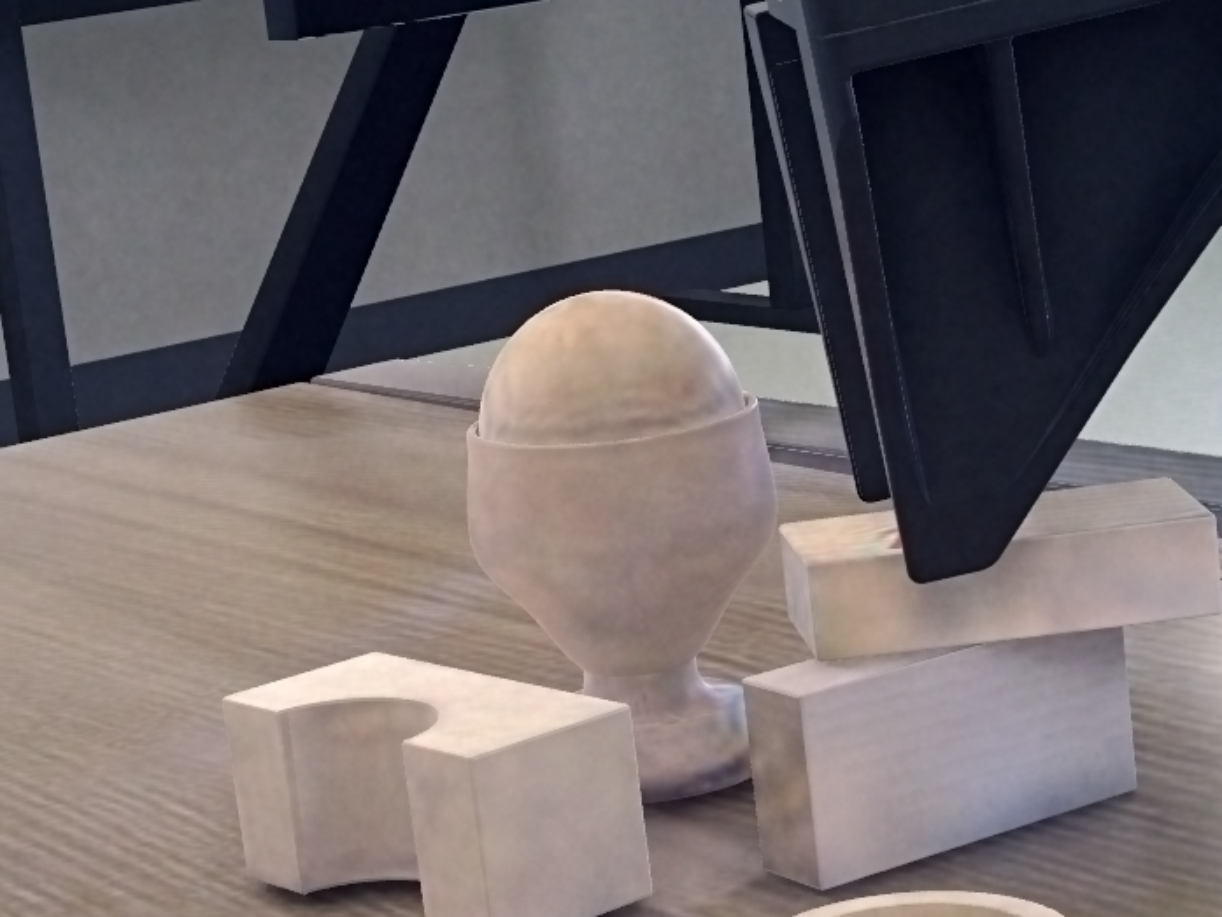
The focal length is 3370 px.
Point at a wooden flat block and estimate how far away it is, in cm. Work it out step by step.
Location: (895, 758)
Endpoints: (931, 649), (954, 848)
Size in the image = sqrt((954 - 931)^2 + (848 - 649)^2) = 200 px
Real size: about 3.0 cm
Distance = focal length * real size / size in the image = 3370 * 3.0 / 200 = 50.5 cm
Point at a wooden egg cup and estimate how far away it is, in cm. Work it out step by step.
Location: (668, 570)
Endpoints: (614, 441), (655, 803)
Size in the image = sqrt((655 - 614)^2 + (803 - 441)^2) = 364 px
Real size: about 5.9 cm
Distance = focal length * real size / size in the image = 3370 * 5.9 / 364 = 54.6 cm
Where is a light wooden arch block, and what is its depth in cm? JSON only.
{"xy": [330, 802], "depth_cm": 50.3}
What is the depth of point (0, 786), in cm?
58.7
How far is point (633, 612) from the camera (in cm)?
52.8
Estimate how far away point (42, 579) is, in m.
0.75
